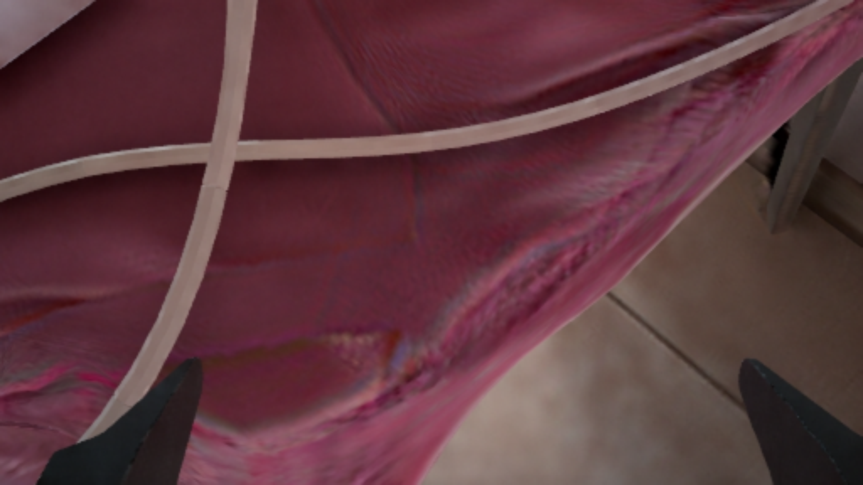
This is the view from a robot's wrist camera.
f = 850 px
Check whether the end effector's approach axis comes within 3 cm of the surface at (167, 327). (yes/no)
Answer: no
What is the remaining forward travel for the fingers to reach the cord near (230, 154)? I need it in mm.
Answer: about 51 mm
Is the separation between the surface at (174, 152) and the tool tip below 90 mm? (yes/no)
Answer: no
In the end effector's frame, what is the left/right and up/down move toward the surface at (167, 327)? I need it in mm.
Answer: left by 69 mm; down by 16 mm
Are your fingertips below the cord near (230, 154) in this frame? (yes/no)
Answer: yes
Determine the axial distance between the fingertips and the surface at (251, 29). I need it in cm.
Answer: about 7.4 cm
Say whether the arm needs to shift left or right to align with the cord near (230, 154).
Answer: left
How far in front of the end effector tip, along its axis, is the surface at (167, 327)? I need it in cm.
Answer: about 2.4 cm
